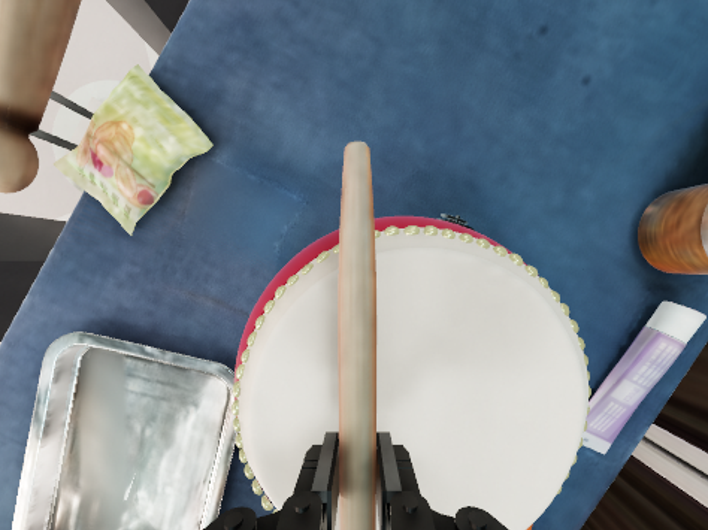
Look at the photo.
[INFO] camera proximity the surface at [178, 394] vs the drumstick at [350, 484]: the drumstick at [350, 484]
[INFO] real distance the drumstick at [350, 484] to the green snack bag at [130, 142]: 29.2 cm
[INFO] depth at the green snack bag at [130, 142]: 24.8 cm
